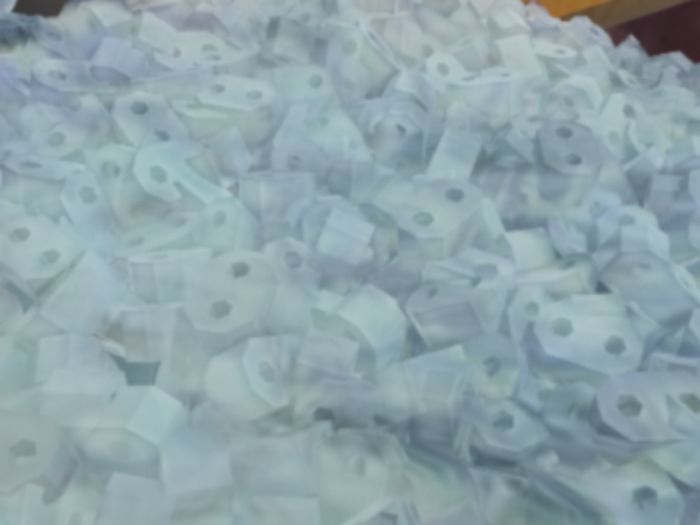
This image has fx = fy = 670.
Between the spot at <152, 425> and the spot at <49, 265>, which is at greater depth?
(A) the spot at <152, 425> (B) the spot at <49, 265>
(B) the spot at <49, 265>

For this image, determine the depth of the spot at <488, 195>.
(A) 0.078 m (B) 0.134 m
(B) 0.134 m

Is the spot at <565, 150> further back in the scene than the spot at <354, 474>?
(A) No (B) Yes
(B) Yes

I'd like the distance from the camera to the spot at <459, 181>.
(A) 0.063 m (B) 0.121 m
(B) 0.121 m

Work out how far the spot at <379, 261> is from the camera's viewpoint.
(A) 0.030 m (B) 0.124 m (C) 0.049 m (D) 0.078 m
(B) 0.124 m

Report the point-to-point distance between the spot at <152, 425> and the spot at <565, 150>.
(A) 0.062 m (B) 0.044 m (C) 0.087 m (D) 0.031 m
(C) 0.087 m

